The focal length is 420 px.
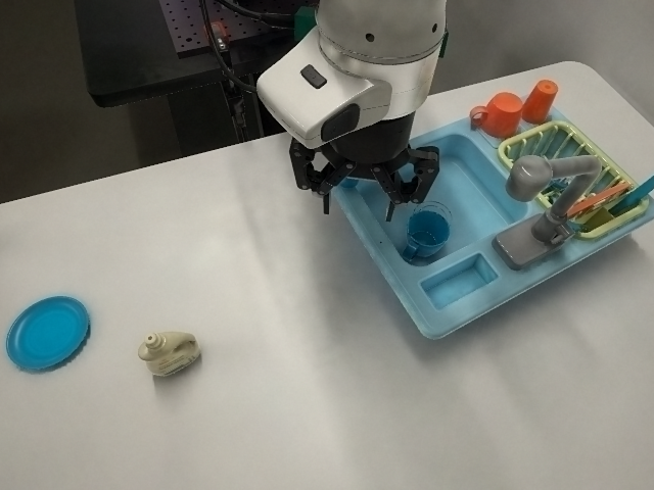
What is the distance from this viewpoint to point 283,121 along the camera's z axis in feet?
0.92

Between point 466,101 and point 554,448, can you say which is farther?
point 466,101

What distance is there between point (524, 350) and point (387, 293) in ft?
0.65

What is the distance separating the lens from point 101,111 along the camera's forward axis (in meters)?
1.73

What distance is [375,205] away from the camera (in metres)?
0.62

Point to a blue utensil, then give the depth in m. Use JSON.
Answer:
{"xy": [633, 198], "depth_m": 0.542}

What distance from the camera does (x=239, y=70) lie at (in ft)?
2.26

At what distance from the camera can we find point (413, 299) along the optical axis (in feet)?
1.58

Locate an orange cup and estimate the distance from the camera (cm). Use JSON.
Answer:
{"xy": [543, 96], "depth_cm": 58.0}

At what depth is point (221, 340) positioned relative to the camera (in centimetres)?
56.1

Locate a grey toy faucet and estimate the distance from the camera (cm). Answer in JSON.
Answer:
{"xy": [542, 232], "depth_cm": 48.8}

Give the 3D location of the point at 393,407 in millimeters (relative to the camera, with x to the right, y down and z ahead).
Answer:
(84, 203, 513)

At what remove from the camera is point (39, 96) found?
1777 mm

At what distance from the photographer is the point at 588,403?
1.670 ft

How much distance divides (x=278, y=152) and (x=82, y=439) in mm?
494

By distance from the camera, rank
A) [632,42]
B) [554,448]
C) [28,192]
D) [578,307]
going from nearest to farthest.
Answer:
[554,448] → [578,307] → [632,42] → [28,192]

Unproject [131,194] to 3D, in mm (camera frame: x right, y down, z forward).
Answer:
(-313, -81, 688)

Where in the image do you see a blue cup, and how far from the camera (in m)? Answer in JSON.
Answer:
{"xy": [420, 225], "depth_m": 0.585}

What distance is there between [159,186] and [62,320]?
24.3 centimetres

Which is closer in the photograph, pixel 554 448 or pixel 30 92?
pixel 554 448

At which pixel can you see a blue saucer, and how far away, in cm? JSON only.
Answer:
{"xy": [40, 343], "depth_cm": 55.9}

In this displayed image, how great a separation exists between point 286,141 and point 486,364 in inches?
19.30
